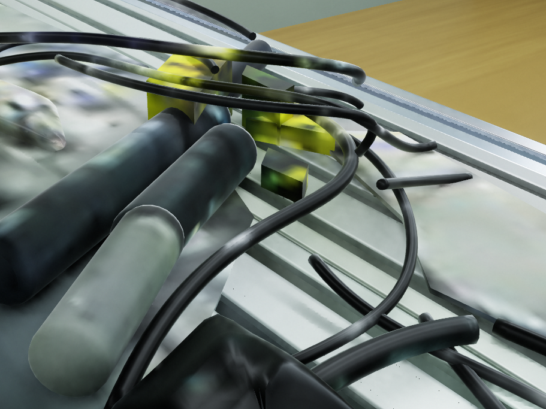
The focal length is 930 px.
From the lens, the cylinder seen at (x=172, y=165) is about 34.4 cm away.
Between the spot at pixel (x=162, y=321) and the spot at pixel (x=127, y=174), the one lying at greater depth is the spot at pixel (x=127, y=174).
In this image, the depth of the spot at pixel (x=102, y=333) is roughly 23.7 cm.
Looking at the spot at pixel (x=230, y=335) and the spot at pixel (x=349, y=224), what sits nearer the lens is the spot at pixel (x=230, y=335).
